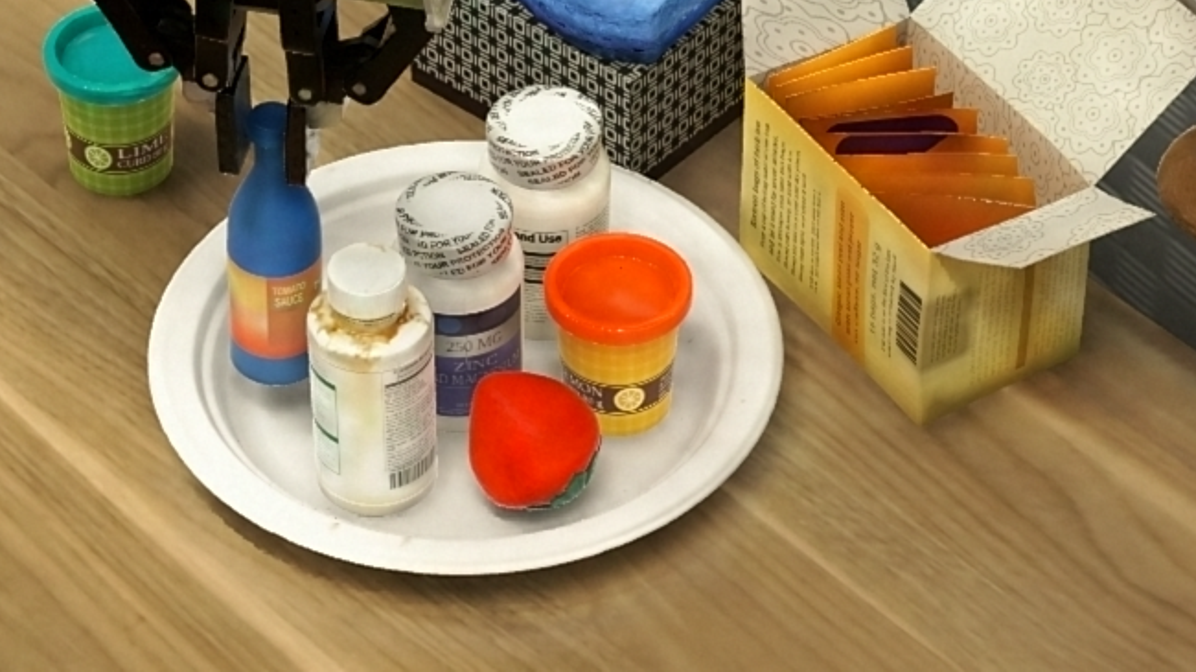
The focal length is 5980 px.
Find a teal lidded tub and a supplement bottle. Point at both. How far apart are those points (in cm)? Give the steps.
Teal lidded tub: pixel (142, 133), depth ≈ 213.9 cm
Supplement bottle: pixel (387, 376), depth ≈ 198.1 cm
Difference in the image plane ≈ 11.4 cm
Depth difference = 213.9 − 198.1 = 15.8 cm
Total distance = √(difference in the image plane² + depth difference²) = √(11.4² + 15.8²) = 19.5 cm
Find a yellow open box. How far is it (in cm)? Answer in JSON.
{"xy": [1009, 48], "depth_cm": 207.2}
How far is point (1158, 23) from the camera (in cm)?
204.1
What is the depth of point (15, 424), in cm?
206.5
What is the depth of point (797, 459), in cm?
204.0
